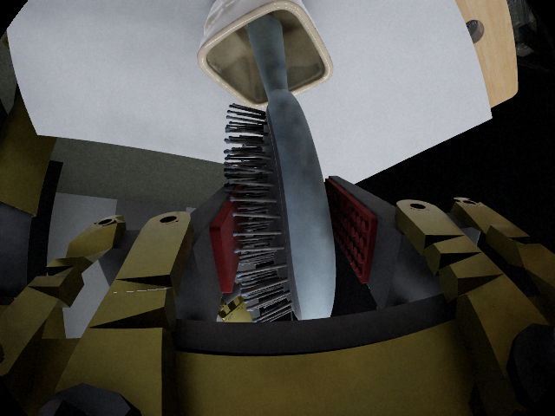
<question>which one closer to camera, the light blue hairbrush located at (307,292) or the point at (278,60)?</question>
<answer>The light blue hairbrush located at (307,292).</answer>
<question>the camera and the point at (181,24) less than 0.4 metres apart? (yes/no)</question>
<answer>Yes.</answer>
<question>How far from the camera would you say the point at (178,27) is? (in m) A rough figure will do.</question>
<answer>Approximately 0.17 metres.</answer>
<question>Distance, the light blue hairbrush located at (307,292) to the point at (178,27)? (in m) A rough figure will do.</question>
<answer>Approximately 0.27 metres.</answer>
